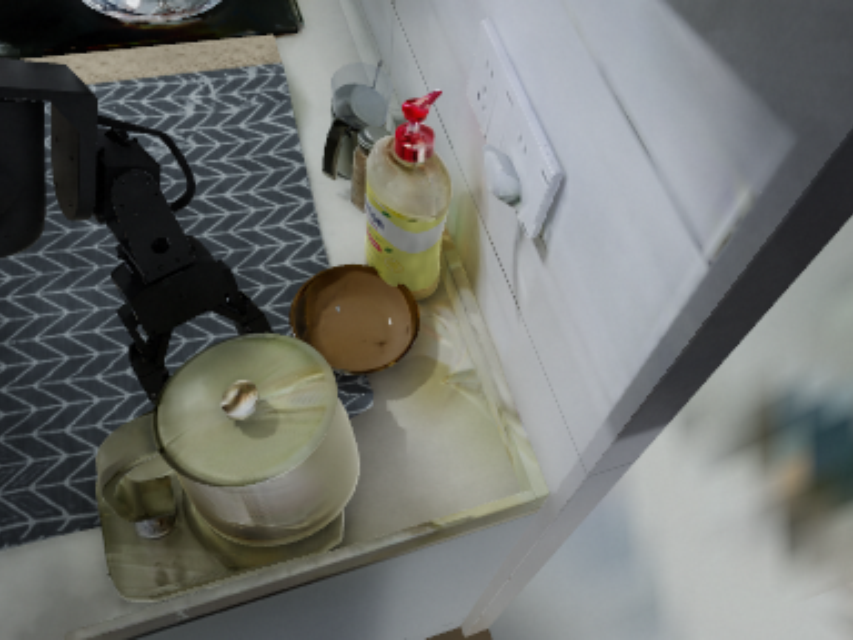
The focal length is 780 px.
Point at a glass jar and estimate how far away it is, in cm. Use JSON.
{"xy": [343, 136], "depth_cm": 91.4}
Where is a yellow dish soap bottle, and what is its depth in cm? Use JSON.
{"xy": [423, 196], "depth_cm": 76.8}
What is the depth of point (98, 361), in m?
0.824
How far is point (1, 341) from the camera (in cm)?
81.9
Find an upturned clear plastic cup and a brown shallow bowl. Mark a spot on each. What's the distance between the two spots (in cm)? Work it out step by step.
Upturned clear plastic cup: pixel (360, 85), depth ≈ 90.4 cm
Brown shallow bowl: pixel (367, 303), depth ≈ 90.4 cm
Gap across the image ≈ 25.2 cm
Depth gap = 90.4 - 90.4 = 0.0 cm
Distance = sqrt(gap across the image^2 + depth gap^2) = sqrt(25.2^2 + 0.0^2) = 25.2 cm
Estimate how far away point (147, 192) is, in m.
0.585
